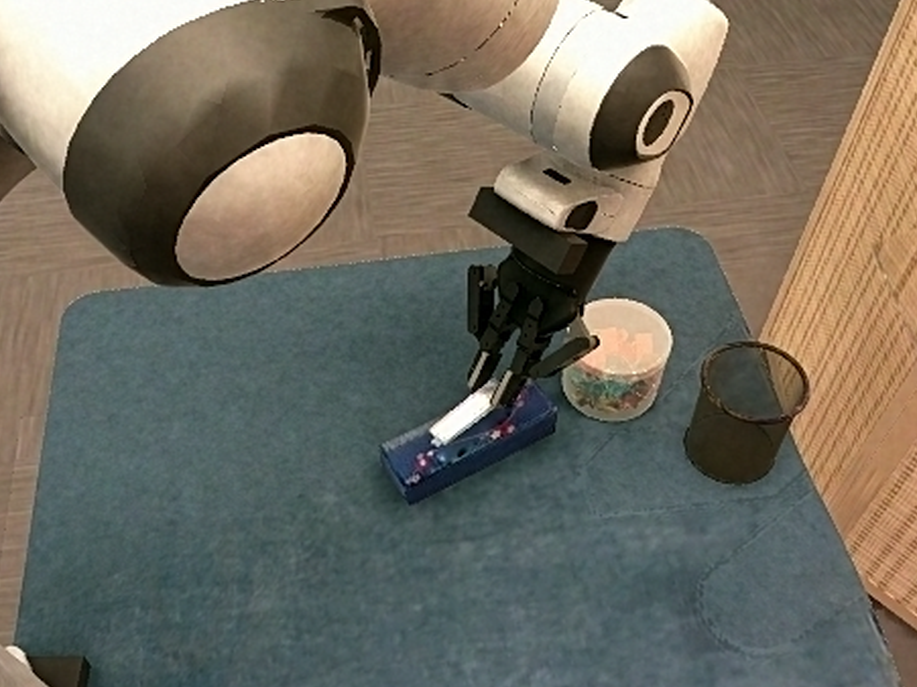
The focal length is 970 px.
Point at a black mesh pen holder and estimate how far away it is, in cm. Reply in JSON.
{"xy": [735, 429], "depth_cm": 82.1}
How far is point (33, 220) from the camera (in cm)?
225.8
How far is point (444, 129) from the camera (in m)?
2.411
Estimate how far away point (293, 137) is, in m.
0.299
